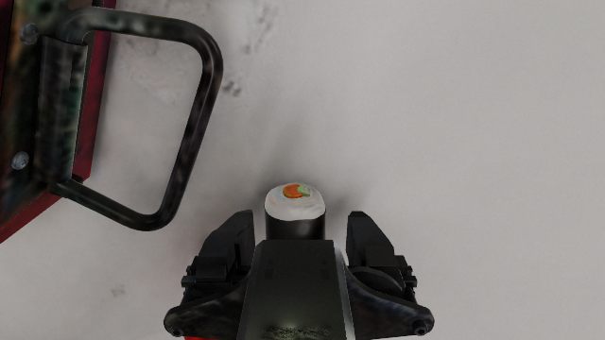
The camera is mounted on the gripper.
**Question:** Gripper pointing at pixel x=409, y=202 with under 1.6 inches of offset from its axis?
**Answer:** no

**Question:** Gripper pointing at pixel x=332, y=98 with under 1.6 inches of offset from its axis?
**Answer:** no

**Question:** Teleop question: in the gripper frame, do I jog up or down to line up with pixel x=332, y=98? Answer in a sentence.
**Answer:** For pointing at pixel x=332, y=98, the required vertical shift in the gripper's own frame is up.

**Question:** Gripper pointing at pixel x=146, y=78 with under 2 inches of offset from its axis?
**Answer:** no

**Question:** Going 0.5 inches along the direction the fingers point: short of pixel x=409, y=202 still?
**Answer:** yes

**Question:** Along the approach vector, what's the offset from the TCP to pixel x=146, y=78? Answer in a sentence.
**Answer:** The gripper's remaining advance to be level with pixel x=146, y=78 is 1.0 inches.

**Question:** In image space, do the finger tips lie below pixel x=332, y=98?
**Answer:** Yes.

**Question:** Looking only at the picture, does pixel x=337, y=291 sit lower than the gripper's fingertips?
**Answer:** Yes.

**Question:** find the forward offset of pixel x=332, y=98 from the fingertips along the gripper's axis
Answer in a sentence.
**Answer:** The approach-axis offset between the TCP and pixel x=332, y=98 is 1.1 inches.

